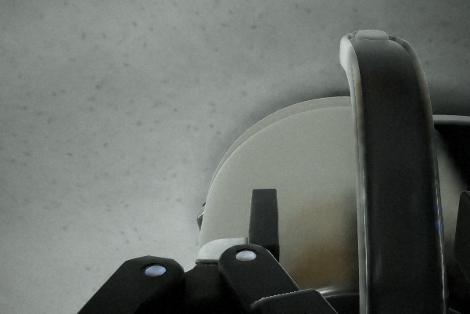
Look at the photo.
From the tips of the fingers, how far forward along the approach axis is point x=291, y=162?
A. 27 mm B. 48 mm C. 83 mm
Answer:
C.
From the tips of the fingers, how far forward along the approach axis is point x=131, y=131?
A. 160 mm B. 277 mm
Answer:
A.
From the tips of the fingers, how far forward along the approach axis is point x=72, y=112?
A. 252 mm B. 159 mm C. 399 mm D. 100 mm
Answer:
B.
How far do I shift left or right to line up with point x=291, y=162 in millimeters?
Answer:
17 mm left.
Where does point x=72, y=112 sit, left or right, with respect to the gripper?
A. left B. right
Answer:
A.
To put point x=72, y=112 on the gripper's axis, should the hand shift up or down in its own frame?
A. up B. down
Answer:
B.
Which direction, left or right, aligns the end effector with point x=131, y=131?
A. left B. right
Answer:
A.
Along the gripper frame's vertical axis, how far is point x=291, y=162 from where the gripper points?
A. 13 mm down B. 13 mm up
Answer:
A.
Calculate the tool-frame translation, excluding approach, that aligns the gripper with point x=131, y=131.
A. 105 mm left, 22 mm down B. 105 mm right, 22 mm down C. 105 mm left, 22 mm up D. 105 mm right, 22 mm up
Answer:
A.
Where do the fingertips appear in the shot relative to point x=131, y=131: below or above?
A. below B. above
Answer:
A.
